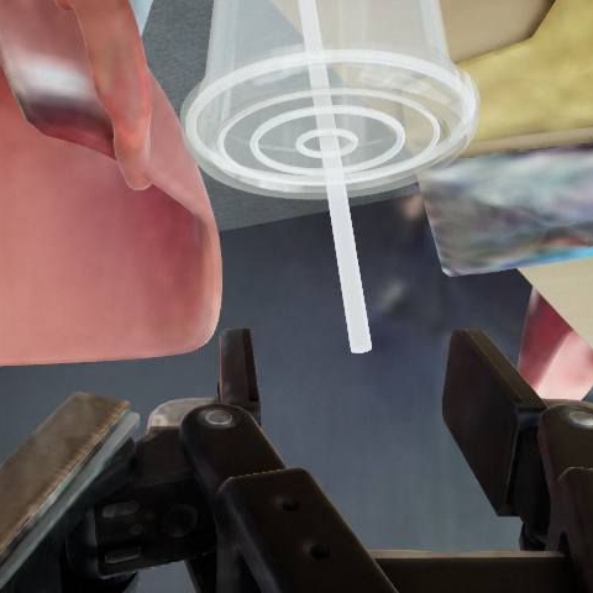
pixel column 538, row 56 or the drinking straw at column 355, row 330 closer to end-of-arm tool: The drinking straw
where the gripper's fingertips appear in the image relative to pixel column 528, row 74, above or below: Below
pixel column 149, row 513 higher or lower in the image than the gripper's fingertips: Lower
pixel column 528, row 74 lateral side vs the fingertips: Right
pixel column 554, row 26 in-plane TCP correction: Right 141 mm, then up 65 mm
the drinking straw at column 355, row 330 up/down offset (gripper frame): Down 13 mm
